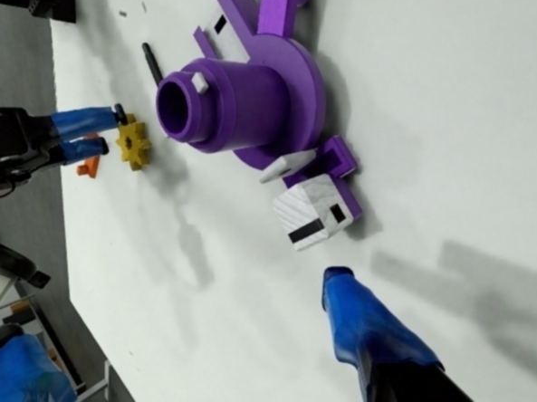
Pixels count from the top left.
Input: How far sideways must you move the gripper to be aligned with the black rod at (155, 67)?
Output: left: 11.5 centimeters
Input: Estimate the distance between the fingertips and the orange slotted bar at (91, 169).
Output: 40.7 centimeters
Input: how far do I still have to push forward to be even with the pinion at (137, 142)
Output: 22.3 centimeters
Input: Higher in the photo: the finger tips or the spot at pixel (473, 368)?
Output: the finger tips
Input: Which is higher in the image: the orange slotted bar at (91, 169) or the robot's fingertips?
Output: the orange slotted bar at (91, 169)
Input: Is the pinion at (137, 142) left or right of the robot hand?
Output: left
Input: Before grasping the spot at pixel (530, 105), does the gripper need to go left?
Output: nope
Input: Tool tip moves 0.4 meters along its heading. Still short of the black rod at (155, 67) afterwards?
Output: nope
